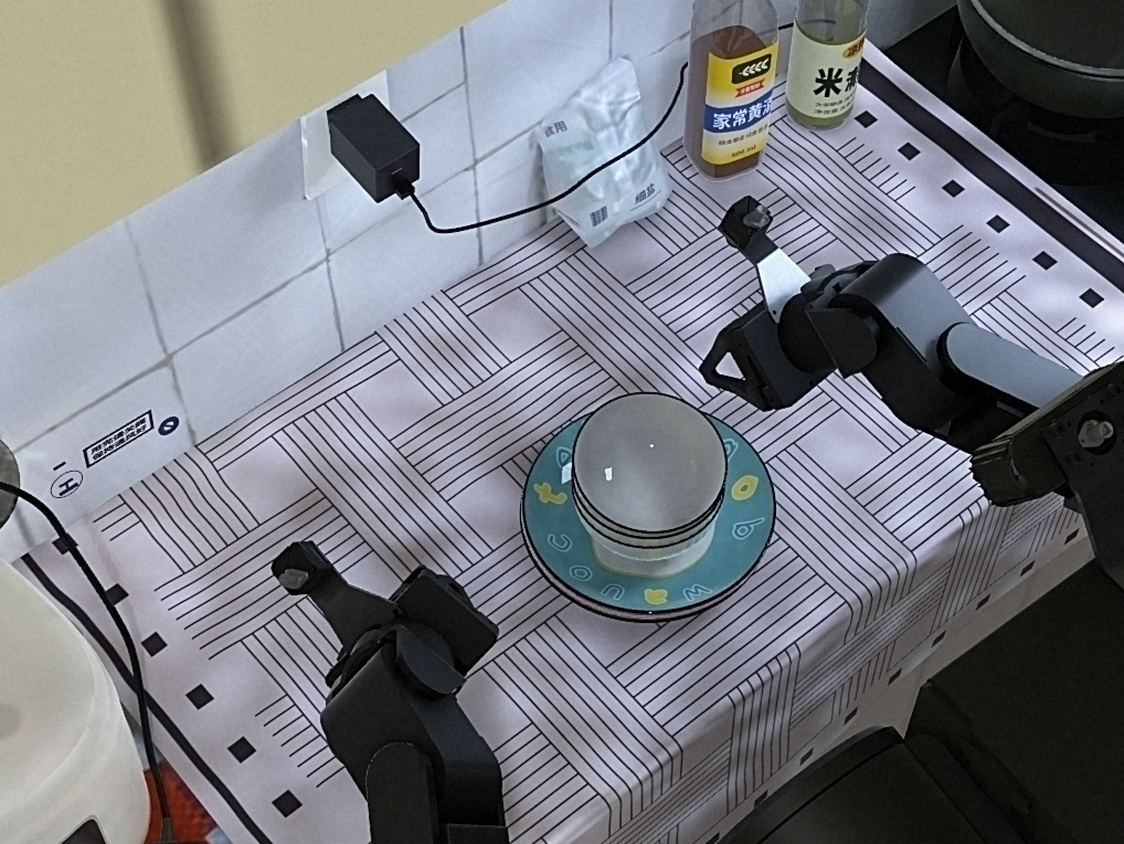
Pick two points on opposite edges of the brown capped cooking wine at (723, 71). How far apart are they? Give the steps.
Physical size ~ 7.6 cm
Opposite edges: (687, 69), (774, 74)
Size in the image = sqrt((774 - 687)**2 + (74 - 69)**2) = 87 px
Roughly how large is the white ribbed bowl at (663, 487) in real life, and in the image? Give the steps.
Physical size ~ 11.7 cm
Opposite edges: (572, 464), (727, 464)
Size in the image = 727 - 572 = 155 px
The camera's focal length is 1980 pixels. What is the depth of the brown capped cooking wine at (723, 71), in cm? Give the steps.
Distance from the camera = focal length * physical size / size in the image = 1980 * 7.6 / 87 = 173.0 cm
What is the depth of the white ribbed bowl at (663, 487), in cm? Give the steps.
Distance from the camera = focal length * physical size / size in the image = 1980 * 11.7 / 155 = 149.5 cm
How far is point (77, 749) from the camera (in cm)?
124.1
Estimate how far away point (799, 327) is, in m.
1.358
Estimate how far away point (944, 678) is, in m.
0.887
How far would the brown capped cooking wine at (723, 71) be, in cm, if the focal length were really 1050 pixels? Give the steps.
Distance from the camera = focal length * physical size / size in the image = 1050 * 7.6 / 87 = 91.7 cm
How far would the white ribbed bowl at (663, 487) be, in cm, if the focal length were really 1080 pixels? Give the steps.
Distance from the camera = focal length * physical size / size in the image = 1080 * 11.7 / 155 = 81.5 cm
